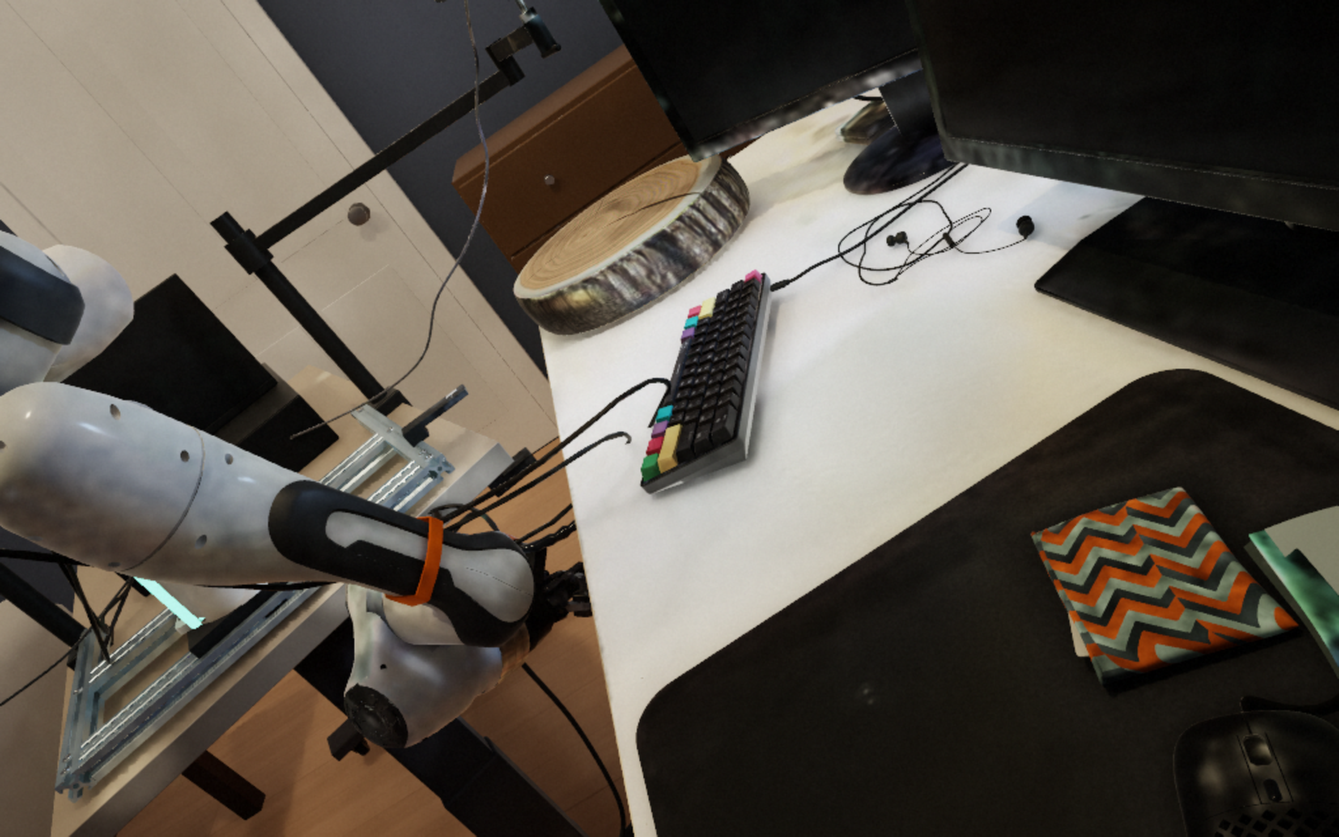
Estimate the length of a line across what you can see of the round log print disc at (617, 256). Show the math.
Real span ≈ 34.9 cm
Edge pixels: (528, 316), (740, 175)
Span in the image = √((740 - 528)² + (316 - 175)²) = 255 px
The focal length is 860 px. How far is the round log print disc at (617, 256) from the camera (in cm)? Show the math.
Depth = focal length · real span / span in the image = 860 · 34.9 / 255 = 117.7 cm
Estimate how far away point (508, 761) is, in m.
1.144
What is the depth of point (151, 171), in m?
2.310
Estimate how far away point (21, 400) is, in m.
0.521
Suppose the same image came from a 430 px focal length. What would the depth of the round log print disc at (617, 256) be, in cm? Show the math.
Depth = focal length · real span / span in the image = 430 · 34.9 / 255 = 58.9 cm
